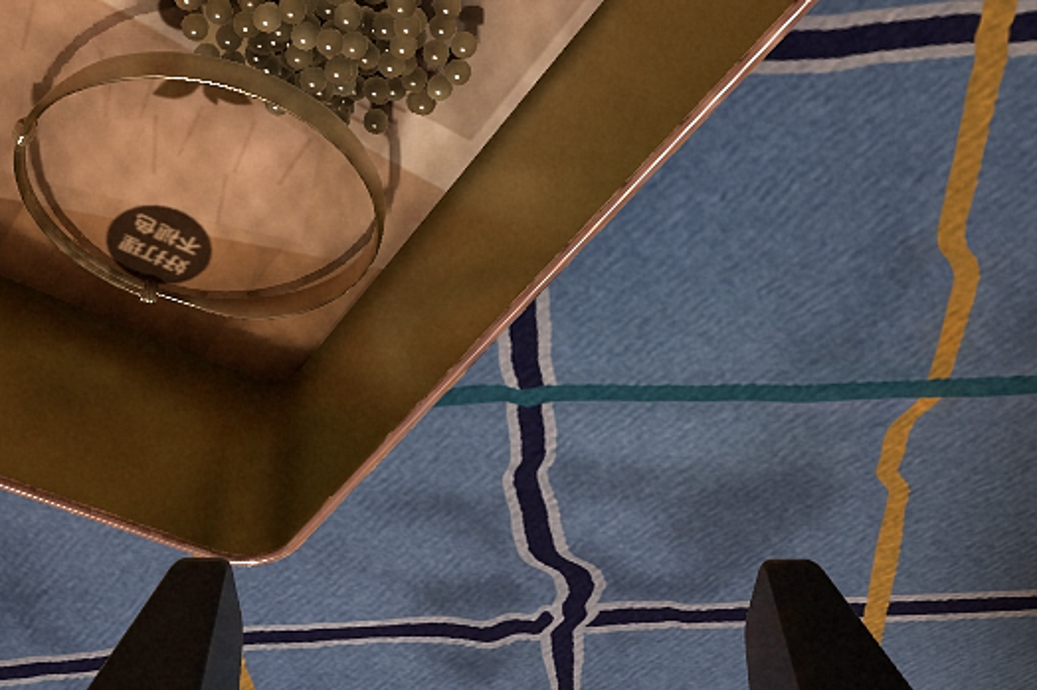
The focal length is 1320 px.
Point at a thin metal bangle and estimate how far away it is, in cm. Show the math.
Location: (347, 139)
Edges: (14, 153), (385, 213)
Size in the image = sqrt((385 - 14)**2 + (213 - 153)**2) = 376 px
Real size ~ 6.4 cm
Depth = focal length * real size / size in the image = 1320 * 6.4 / 376 = 22.5 cm
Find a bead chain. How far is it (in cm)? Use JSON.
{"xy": [270, 34], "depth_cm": 20.6}
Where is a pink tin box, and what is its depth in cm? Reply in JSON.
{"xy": [137, 449], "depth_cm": 24.8}
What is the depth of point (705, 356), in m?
0.269
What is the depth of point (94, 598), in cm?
32.3
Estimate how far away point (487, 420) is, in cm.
28.6
